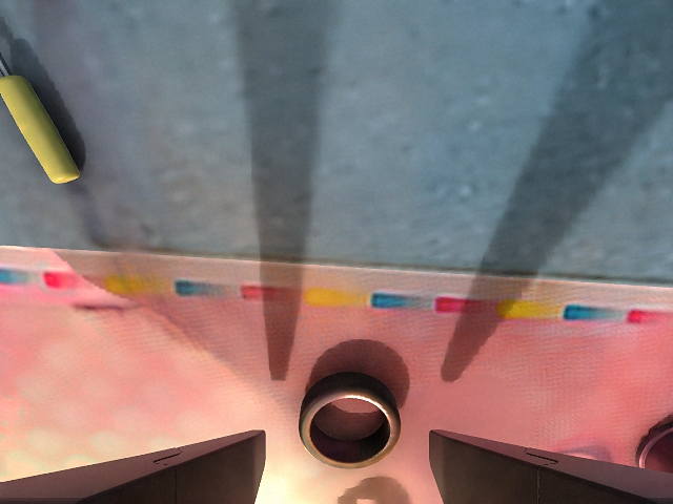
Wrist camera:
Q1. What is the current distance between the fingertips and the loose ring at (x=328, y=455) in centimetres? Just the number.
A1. 1.1

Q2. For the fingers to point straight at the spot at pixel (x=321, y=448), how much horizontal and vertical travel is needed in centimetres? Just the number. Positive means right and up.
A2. [-0.8, -0.5]

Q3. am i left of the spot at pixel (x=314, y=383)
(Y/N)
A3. N

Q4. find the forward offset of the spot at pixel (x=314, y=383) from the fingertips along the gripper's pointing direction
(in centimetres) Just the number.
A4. 0.6

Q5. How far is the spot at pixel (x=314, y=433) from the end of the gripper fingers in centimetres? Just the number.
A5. 1.3

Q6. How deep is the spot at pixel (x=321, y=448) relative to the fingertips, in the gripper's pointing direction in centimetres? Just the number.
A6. 0.6

